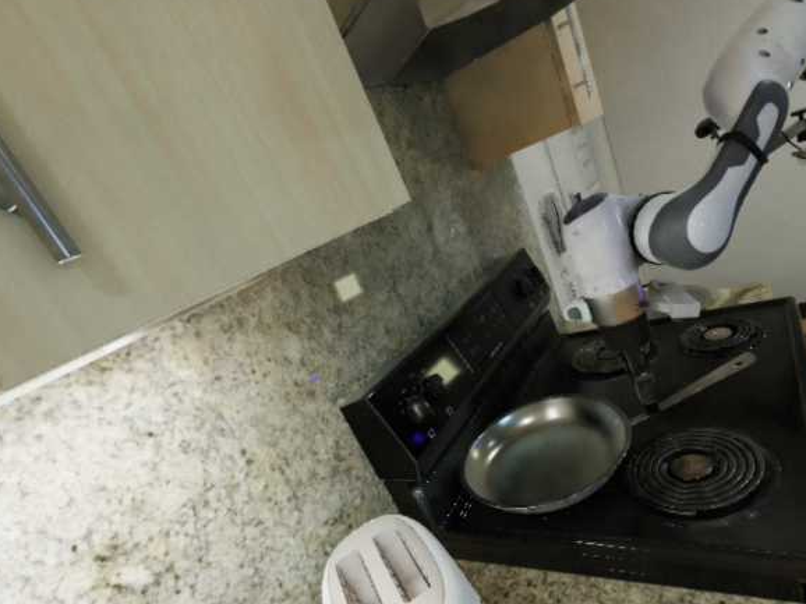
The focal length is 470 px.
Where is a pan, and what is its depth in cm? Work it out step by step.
Pixel: (526, 469)
Edges: (461, 483), (631, 426)
Size in the image = sqrt((631 - 461)^2 + (483 - 426)^2) = 179 px
True size: about 30.8 cm
Distance from the camera = focal length * true size / size in the image = 470 * 30.8 / 179 = 80.9 cm
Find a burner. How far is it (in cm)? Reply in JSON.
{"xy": [663, 447], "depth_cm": 79.5}
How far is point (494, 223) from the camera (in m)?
1.325
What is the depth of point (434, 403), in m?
0.846
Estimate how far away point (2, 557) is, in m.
0.438
